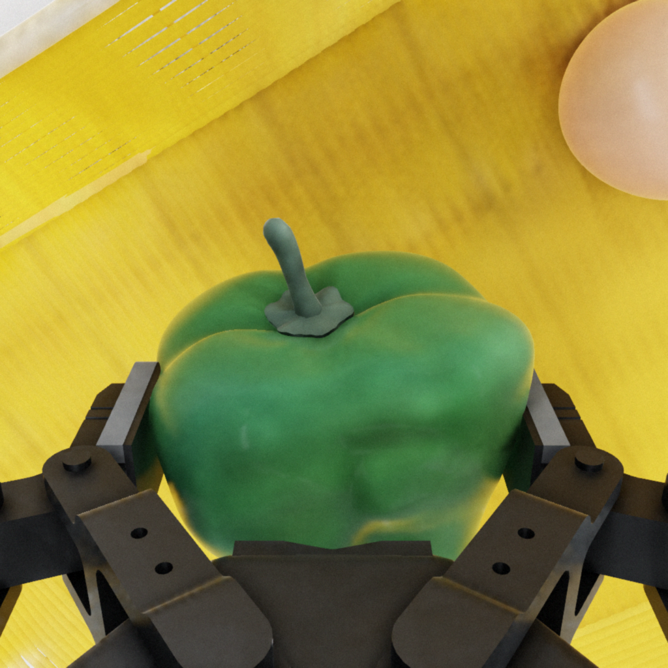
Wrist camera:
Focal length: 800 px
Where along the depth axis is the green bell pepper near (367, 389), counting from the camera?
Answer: Around 142 mm.
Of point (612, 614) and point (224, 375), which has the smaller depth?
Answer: Point (224, 375).
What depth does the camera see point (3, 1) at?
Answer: Roughly 234 mm from the viewpoint.
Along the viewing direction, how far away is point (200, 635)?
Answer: Point (200, 635) sits about 98 mm away.
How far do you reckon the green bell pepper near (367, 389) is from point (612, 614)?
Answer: I'd say 233 mm.
